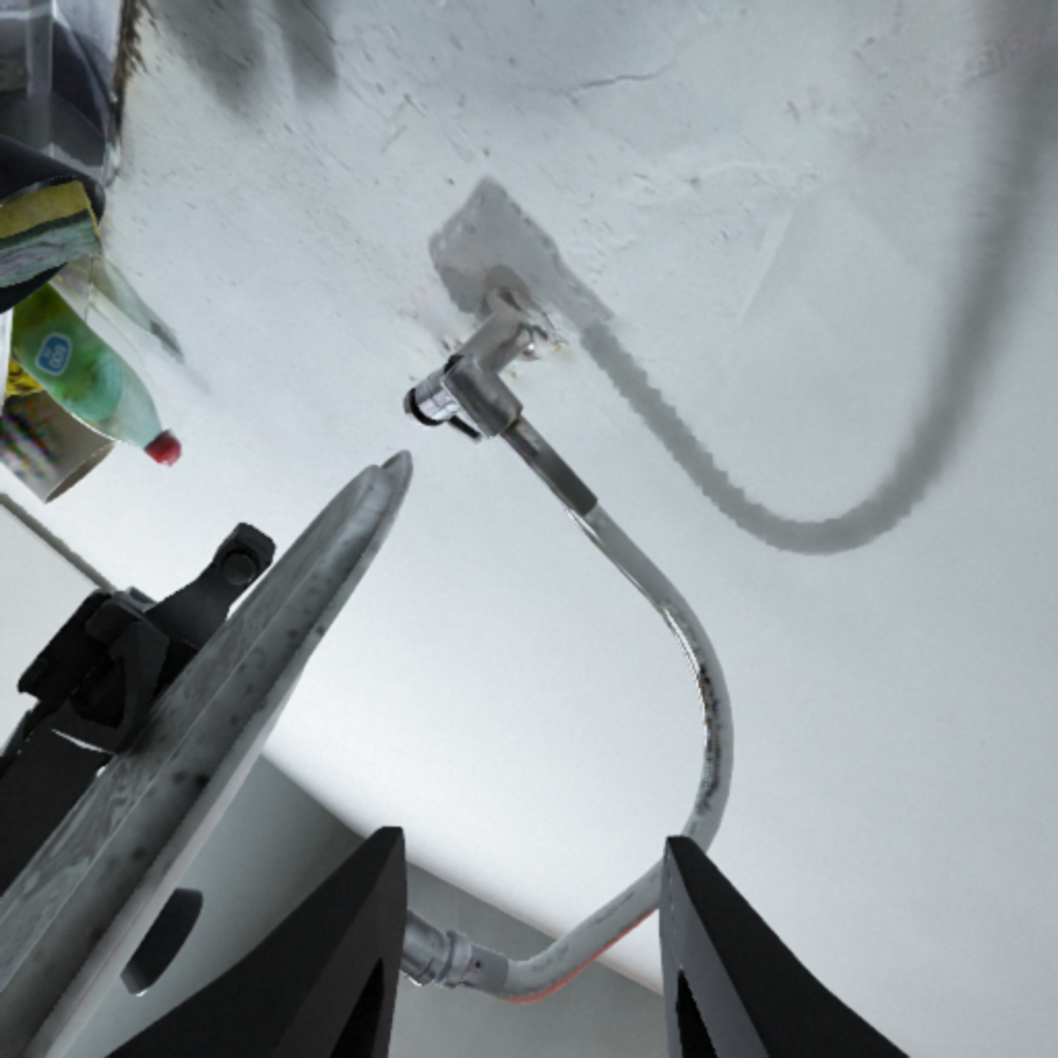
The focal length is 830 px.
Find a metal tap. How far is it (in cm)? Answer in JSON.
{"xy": [494, 416], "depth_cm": 42.0}
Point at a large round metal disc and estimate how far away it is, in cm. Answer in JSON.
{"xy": [50, 959], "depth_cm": 11.8}
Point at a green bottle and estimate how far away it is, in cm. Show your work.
Location: (65, 337)
Opposite edges: (57, 400), (110, 347)
Span in the image = √((110 - 57)² + (400 - 347)²) = 75 px
Actual span ≈ 6.6 cm
Depth = focal length · actual span / span in the image = 830 · 6.6 / 75 = 73.0 cm
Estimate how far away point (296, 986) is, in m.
0.066
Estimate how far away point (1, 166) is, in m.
0.477
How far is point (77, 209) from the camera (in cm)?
51.5
